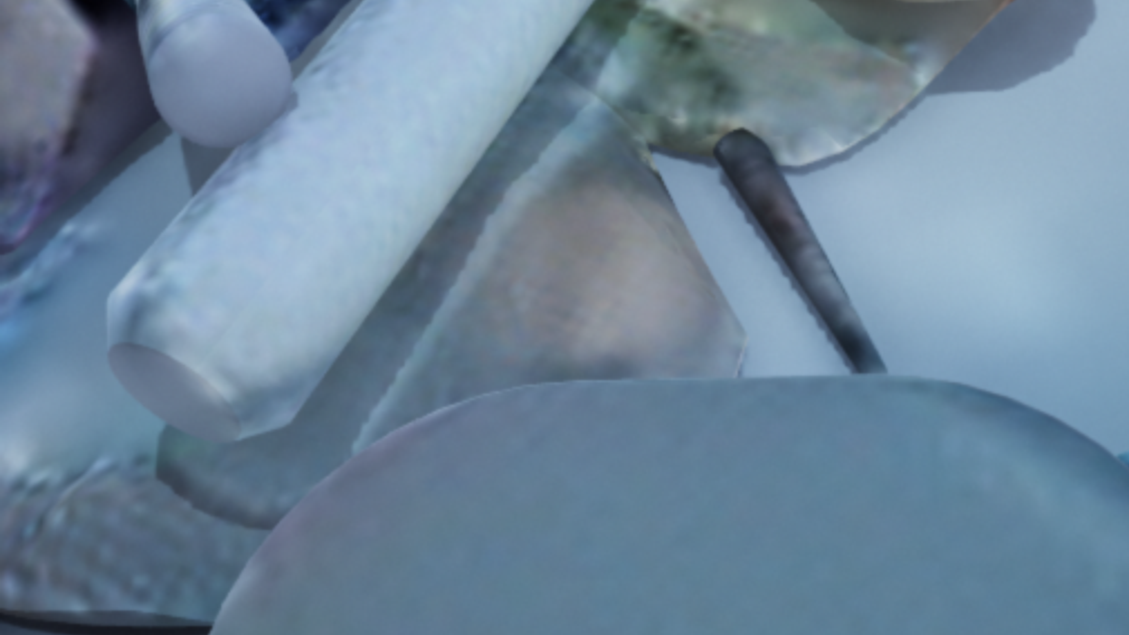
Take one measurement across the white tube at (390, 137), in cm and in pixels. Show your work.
True size ~ 2.3 cm
Opposite edges: (306, 65), (455, 193)
Size in the image = sqrt((455 - 306)**2 + (193 - 65)**2) = 196 px
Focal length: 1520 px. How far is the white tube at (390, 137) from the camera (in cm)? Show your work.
Depth = focal length * true size / size in the image = 1520 * 2.3 / 196 = 17.8 cm
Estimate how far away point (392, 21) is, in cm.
17.9
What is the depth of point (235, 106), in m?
0.167
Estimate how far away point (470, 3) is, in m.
0.184
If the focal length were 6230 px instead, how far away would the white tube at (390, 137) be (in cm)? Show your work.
Depth = focal length * true size / size in the image = 6230 * 2.3 / 196 = 73.1 cm
